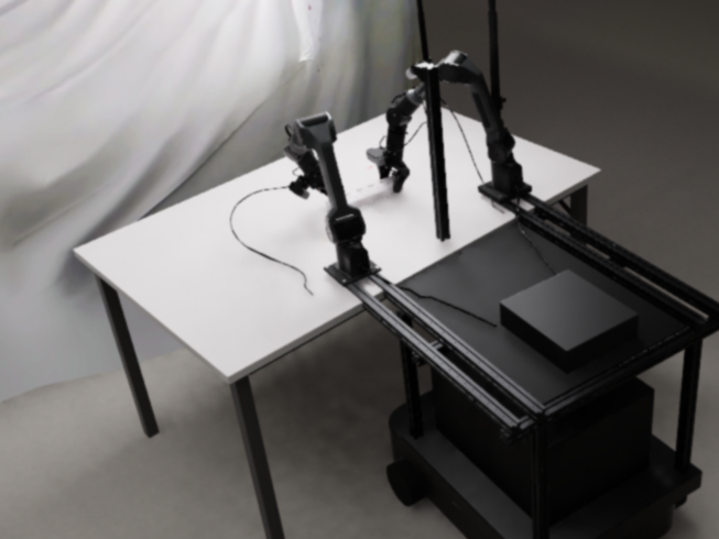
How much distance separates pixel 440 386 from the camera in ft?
9.15

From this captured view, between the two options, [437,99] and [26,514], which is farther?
[26,514]

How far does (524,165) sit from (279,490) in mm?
1298

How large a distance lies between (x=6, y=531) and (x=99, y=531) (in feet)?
0.99

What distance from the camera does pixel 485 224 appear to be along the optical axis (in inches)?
114.42

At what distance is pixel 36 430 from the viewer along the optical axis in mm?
3531

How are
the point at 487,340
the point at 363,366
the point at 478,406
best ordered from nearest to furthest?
the point at 478,406
the point at 487,340
the point at 363,366

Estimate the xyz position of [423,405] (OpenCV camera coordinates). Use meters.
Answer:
(0.201, 0.427, 3.108)

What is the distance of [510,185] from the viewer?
116.48 inches

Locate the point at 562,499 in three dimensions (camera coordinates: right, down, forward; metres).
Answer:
(0.524, 0.597, 2.539)

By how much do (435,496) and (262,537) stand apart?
0.54 m

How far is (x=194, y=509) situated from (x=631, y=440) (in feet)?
4.50

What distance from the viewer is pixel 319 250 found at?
9.482 feet

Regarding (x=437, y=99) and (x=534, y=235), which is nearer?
(x=437, y=99)

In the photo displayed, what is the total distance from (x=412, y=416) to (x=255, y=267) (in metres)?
0.62

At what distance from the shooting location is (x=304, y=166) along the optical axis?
2.93 metres

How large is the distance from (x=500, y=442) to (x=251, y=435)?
65.2 cm

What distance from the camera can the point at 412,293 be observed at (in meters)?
2.67

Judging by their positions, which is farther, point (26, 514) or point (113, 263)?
point (26, 514)

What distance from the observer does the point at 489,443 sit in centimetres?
265.1

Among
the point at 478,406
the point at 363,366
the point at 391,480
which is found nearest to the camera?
the point at 478,406

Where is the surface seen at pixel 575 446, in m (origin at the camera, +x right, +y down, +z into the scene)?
(0.542, 0.444, 2.466)

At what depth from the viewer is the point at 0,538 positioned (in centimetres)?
312.0
